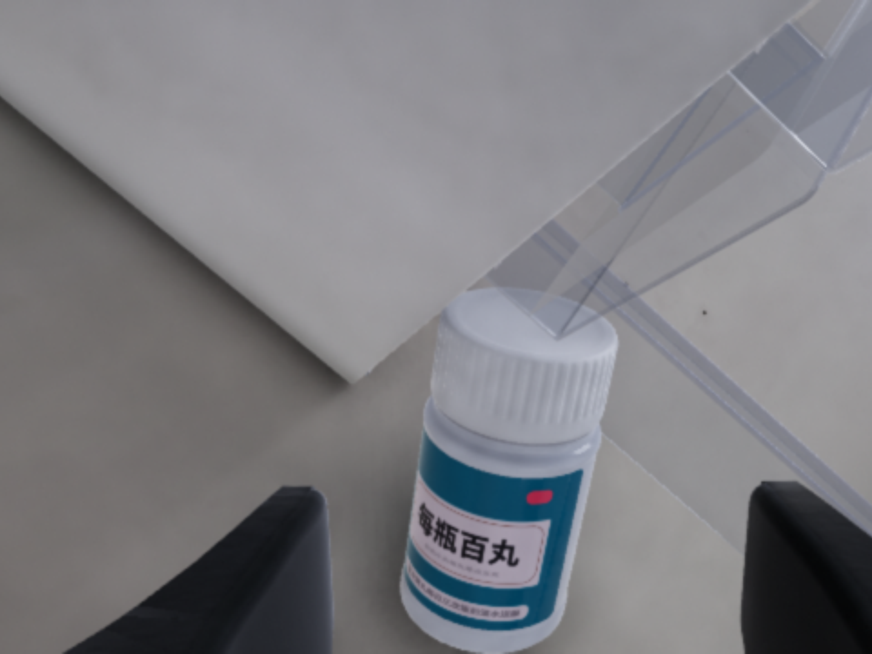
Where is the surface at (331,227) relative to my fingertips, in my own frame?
Left by 0.037 m, up by 0.019 m and forward by 0.084 m

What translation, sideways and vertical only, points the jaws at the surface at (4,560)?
Left by 0.104 m and down by 0.045 m

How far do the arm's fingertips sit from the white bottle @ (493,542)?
About 0.081 m

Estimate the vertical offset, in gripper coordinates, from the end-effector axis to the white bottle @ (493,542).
Down by 0.042 m

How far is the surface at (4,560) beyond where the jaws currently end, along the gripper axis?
About 0.070 m

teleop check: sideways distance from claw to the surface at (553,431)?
Right by 0.004 m

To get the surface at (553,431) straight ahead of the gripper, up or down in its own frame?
Down

